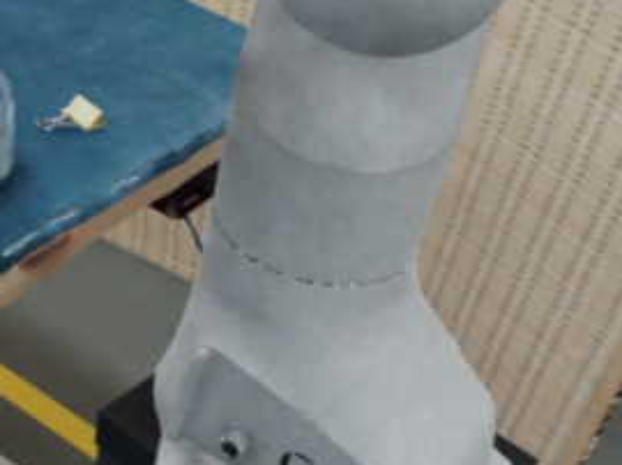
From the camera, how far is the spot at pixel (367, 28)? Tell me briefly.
Depth: 38.6 cm.

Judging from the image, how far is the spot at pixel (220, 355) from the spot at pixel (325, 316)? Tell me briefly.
Around 6.1 cm, point to point.

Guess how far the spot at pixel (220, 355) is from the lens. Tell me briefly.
Roughly 56.1 cm from the viewpoint.

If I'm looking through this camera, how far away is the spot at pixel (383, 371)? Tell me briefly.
Close to 55.6 cm.

